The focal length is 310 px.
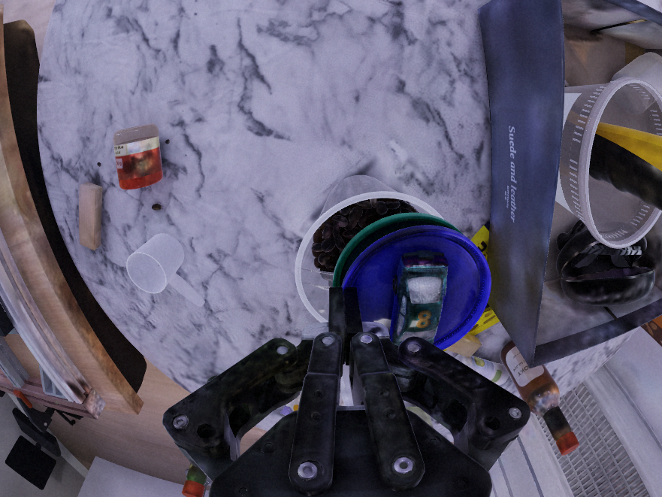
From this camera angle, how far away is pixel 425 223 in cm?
16.1

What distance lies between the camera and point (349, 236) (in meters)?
0.201

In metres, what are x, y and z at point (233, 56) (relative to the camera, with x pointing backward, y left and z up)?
(-0.225, 0.084, 0.166)

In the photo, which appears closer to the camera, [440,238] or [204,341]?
[440,238]

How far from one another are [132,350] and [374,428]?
51.0 cm

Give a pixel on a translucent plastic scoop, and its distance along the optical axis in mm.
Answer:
[161, 259], 263 mm

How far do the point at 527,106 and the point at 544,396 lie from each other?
31.3 cm

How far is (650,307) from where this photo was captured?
0.228 metres

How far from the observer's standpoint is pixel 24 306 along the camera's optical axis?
0.268 meters

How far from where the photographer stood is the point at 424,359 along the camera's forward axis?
10.9cm

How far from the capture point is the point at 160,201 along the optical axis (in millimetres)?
281

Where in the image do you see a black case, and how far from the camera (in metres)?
[600, 283], 0.231 metres

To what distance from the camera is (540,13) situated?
0.126m

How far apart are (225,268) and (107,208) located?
0.157m

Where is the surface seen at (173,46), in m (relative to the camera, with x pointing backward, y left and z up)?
(-0.216, 0.143, 0.184)

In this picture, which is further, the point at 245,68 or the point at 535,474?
the point at 535,474

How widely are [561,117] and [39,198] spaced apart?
0.534m

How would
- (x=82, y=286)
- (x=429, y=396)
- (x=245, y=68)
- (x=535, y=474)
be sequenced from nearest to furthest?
(x=429, y=396)
(x=245, y=68)
(x=82, y=286)
(x=535, y=474)

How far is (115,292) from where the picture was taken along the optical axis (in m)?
0.332
